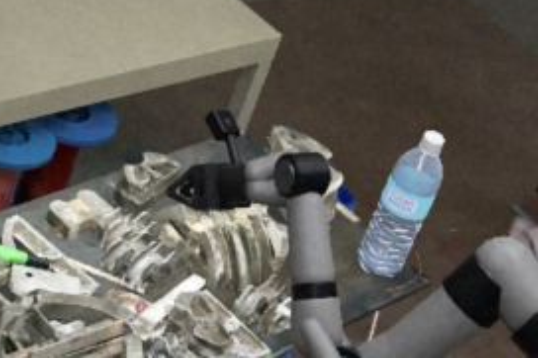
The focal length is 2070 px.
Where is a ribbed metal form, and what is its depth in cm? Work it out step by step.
Position in the image: (153, 271)
Edge pixels: (122, 277), (177, 254)
Apparent size = √((177 − 122)² + (277 − 254)²) = 60 px
Real size ≈ 9.5 cm
Distance from the camera = focal length × real size / apparent size = 2070 × 9.5 / 60 = 327.8 cm
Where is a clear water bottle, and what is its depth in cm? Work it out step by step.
Position in the image: (408, 200)
Edge pixels: (378, 202), (421, 222)
Apparent size = √((421 − 378)² + (222 − 202)²) = 47 px
Real size ≈ 7.4 cm
Distance from the camera = focal length × real size / apparent size = 2070 × 7.4 / 47 = 325.9 cm
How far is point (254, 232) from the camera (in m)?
3.252
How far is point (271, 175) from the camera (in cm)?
294.9
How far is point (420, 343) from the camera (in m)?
2.759
